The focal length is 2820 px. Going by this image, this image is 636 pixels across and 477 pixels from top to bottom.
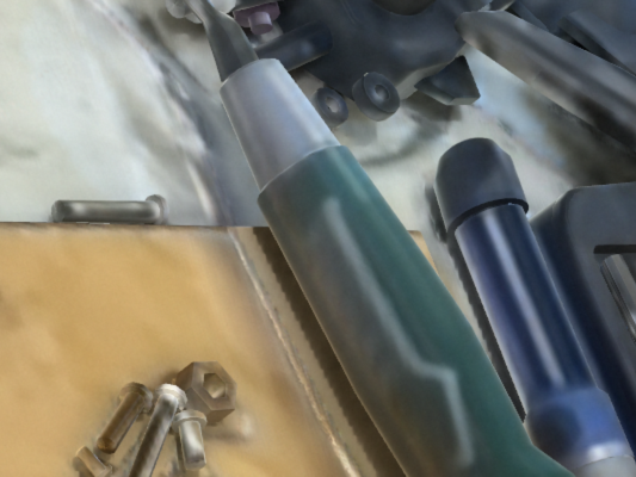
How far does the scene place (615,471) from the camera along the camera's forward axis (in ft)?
1.900

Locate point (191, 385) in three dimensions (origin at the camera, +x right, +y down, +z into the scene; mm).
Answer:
(-23, 27, 520)

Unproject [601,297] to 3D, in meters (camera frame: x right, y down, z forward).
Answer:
(0.061, 0.013, 0.604)

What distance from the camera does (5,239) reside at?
1.701ft

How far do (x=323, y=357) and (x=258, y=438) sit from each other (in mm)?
30

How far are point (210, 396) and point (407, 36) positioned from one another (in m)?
0.121

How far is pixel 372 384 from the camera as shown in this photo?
21.25 inches

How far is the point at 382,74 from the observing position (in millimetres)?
610

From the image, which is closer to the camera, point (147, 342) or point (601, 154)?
point (147, 342)

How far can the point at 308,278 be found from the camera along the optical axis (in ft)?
1.798

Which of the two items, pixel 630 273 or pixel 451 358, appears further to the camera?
pixel 630 273

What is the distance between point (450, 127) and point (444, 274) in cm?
4.4

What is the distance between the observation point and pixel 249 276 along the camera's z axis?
0.556 m

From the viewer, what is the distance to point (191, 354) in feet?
1.754

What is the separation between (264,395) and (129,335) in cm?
3.2

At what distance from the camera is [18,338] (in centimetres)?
50.8

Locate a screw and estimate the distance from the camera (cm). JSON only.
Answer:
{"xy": [143, 398], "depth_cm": 51.2}

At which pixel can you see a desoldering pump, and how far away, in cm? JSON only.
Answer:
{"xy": [576, 434], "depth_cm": 58.3}
